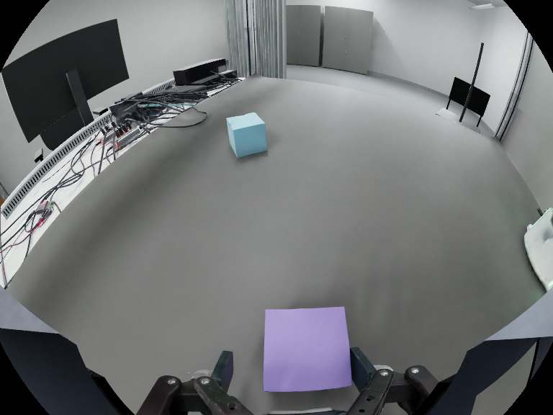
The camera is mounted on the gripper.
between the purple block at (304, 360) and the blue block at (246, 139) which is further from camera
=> The blue block.
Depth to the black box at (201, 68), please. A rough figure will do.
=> 74 cm.
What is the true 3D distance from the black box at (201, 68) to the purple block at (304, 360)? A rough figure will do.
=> 101 cm.
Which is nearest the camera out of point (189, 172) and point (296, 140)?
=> Point (189, 172).
